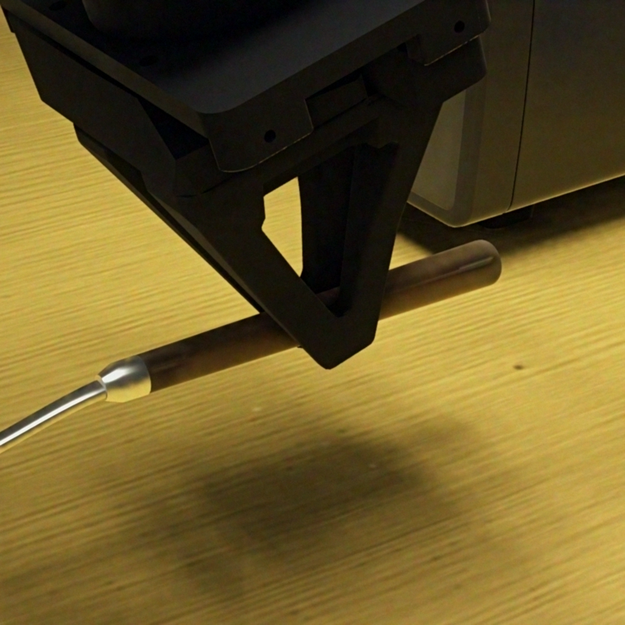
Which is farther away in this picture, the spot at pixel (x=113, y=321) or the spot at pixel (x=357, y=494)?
The spot at pixel (x=113, y=321)
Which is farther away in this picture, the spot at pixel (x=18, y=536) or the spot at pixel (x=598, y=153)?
The spot at pixel (x=598, y=153)
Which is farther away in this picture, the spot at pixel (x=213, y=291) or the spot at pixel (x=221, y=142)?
The spot at pixel (x=213, y=291)
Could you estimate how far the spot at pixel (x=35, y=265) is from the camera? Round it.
0.58 m
